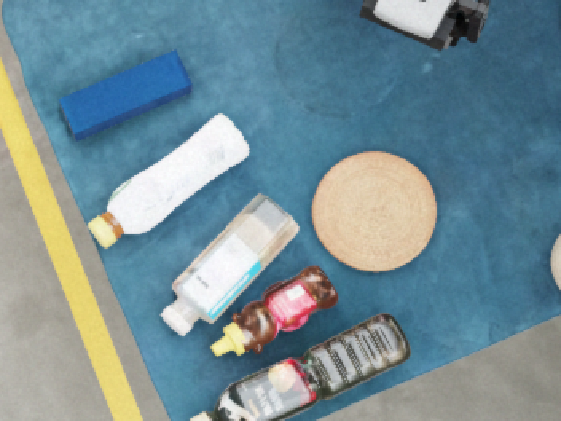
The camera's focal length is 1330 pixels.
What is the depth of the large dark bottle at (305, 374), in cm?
161.3
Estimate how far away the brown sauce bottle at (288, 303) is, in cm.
164.3
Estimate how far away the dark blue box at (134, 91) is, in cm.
171.1
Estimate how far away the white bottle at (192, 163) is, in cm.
166.0
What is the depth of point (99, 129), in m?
1.725
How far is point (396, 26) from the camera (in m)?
1.311
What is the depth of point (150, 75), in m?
1.711
